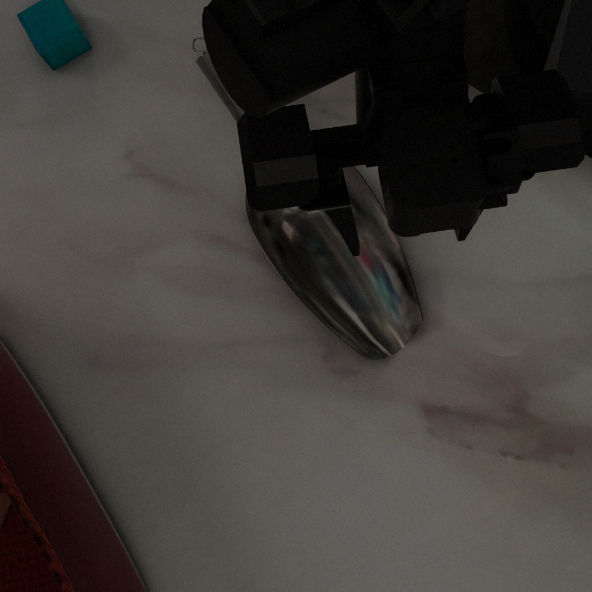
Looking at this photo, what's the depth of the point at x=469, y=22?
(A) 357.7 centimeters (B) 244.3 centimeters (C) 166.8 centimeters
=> C
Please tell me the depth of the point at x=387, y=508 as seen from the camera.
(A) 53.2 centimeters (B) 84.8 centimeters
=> B
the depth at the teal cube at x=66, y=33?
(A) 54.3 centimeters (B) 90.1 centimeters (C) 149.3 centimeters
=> B
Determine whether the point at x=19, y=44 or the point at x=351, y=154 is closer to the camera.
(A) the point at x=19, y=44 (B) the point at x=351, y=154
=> B
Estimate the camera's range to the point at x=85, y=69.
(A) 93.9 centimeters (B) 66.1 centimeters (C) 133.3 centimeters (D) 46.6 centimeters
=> A
